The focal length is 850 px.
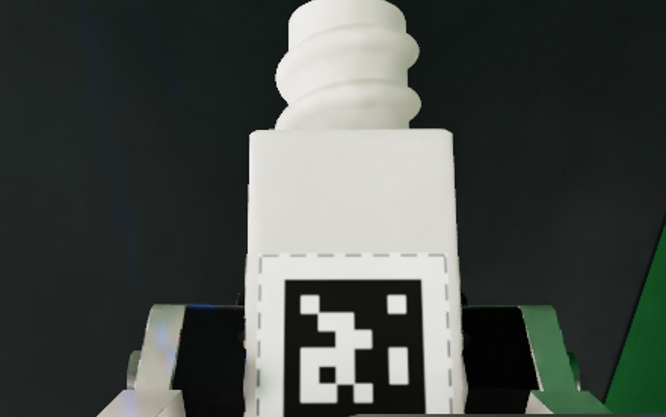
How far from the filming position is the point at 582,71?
0.235 m

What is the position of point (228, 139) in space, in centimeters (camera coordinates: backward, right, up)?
(-22.9, -2.8, 1.8)

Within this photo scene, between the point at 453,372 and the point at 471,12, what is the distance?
5.62 inches

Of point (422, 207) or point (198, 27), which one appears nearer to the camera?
point (422, 207)

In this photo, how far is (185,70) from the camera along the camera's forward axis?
0.758 feet

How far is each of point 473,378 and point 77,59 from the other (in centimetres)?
15.9

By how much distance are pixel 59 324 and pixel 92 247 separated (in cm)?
2.2

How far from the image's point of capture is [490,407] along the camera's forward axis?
115 millimetres

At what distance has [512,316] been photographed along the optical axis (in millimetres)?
122

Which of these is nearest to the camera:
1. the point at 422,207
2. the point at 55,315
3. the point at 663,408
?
the point at 422,207

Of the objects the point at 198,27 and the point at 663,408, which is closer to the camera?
the point at 198,27

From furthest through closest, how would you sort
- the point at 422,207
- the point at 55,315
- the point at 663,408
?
the point at 663,408, the point at 55,315, the point at 422,207

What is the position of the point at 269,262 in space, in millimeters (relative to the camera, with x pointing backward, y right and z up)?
(-120, -9, -8)

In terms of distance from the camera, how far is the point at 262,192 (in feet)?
0.405

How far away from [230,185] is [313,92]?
0.099 meters

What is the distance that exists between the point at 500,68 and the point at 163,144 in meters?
0.094

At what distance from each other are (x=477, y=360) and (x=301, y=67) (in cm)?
5.4

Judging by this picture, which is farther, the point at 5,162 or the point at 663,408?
the point at 663,408

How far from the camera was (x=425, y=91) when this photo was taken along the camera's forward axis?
0.233m

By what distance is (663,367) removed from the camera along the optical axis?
2.704 feet

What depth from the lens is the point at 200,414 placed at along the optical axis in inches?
4.54

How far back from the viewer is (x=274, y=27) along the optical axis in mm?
233

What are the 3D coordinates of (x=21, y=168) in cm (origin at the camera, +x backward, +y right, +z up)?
(-22.7, -8.3, 1.1)
